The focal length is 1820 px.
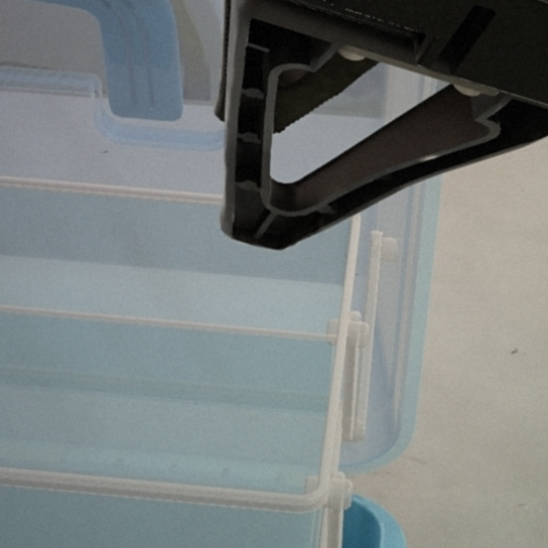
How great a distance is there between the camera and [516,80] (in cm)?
26.3

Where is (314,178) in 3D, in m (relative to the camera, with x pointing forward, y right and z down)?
(0.332, 0.007, -0.017)

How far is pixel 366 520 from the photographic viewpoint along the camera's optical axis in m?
0.469

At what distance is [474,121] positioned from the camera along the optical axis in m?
0.306

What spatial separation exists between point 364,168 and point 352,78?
33 mm

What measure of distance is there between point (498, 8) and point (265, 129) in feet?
0.219

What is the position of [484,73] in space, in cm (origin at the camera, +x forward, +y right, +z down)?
(26.1, 3.0, -2.9)

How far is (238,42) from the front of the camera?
282mm

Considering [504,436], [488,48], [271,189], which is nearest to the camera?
[488,48]

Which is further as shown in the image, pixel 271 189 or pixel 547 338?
pixel 547 338

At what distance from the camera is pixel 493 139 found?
30.9 cm

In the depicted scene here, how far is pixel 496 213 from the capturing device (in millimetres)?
761

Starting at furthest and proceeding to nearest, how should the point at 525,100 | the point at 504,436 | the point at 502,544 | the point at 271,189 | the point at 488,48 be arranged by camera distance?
1. the point at 504,436
2. the point at 502,544
3. the point at 271,189
4. the point at 525,100
5. the point at 488,48

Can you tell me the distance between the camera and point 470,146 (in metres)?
0.313

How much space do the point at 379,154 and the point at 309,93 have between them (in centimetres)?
3.6

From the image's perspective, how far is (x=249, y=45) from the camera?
0.955 feet

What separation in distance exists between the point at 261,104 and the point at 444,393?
1.131ft

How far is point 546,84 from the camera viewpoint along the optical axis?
26.4 cm

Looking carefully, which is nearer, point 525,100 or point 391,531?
point 525,100

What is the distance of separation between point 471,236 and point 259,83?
447mm

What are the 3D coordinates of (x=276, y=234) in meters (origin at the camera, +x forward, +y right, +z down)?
(0.344, 0.000, -0.008)

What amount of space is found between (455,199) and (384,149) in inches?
17.83

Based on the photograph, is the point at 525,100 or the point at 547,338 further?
the point at 547,338
